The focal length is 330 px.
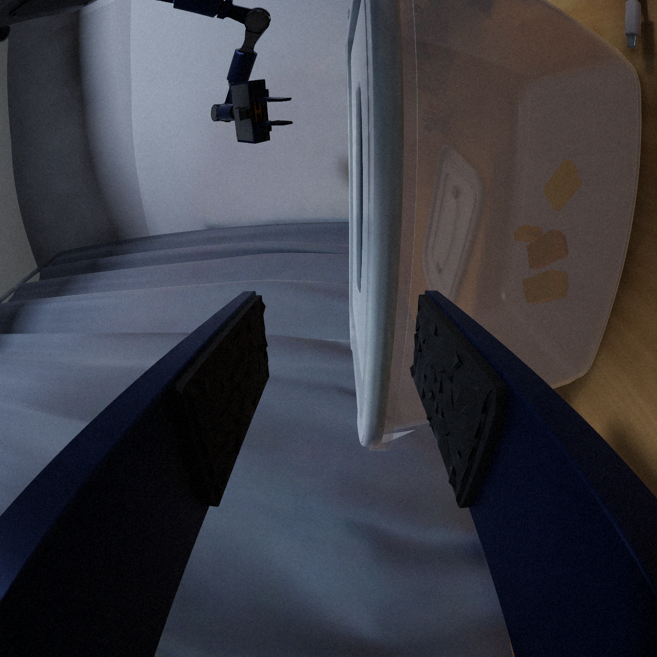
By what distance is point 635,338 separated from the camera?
0.138 m

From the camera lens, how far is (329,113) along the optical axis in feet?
3.378

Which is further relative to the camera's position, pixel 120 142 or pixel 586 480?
pixel 120 142

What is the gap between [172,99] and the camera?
97.5 centimetres

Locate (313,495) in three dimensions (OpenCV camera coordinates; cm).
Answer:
(-1.8, 20.3, 36.7)

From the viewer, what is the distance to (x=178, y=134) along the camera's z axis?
1.048m

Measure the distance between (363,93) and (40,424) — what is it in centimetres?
64.6

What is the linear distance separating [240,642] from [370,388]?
327 mm

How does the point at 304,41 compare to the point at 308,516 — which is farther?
the point at 304,41

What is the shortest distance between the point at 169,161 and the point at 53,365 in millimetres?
935

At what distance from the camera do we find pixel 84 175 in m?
1.095

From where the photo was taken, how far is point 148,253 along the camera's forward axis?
1.157 m

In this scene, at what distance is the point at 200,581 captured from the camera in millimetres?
273

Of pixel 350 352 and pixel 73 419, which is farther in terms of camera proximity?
pixel 350 352

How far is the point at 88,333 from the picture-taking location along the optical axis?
664 mm

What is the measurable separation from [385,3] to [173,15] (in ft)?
4.814

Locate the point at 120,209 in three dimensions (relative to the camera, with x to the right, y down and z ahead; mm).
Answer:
(-929, -531, 1202)

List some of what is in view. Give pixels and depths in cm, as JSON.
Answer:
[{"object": "box lid", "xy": [380, 272], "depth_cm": 12.8}]
